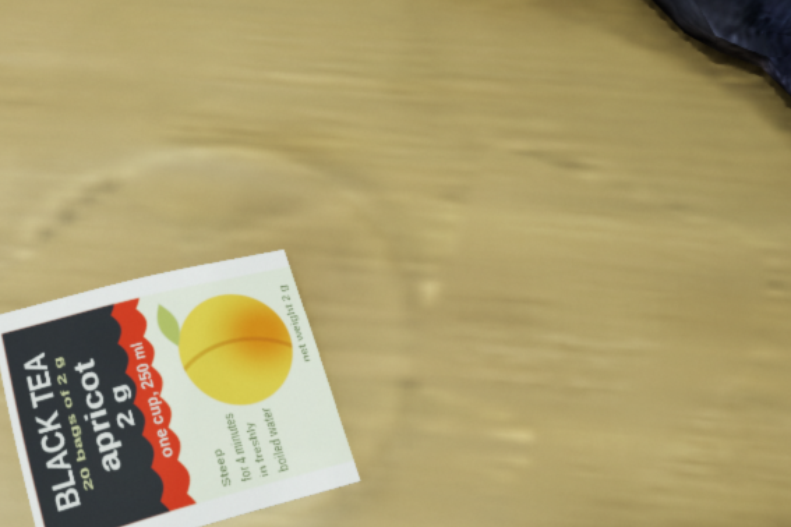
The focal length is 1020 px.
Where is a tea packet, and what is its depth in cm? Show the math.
Location: (169, 371)
Edge pixels: (16, 447), (319, 355)
Size in the image = sqrt((319 - 16)^2 + (447 - 355)^2) = 317 px
True size: about 6.6 cm
Depth = focal length * true size / size in the image = 1020 * 6.6 / 317 = 21.2 cm
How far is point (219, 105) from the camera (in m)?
0.25
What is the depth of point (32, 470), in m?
0.21
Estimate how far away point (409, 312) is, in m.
0.23
